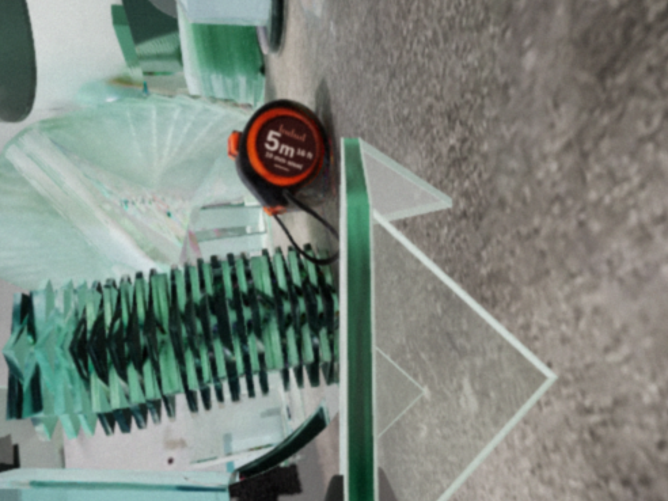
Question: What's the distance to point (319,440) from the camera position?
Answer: 13.8 inches

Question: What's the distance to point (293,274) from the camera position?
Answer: 14.4 inches

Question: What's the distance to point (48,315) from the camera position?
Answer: 13.3 inches

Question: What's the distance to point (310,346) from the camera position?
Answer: 13.7 inches

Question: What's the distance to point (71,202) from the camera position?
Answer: 16.9 inches

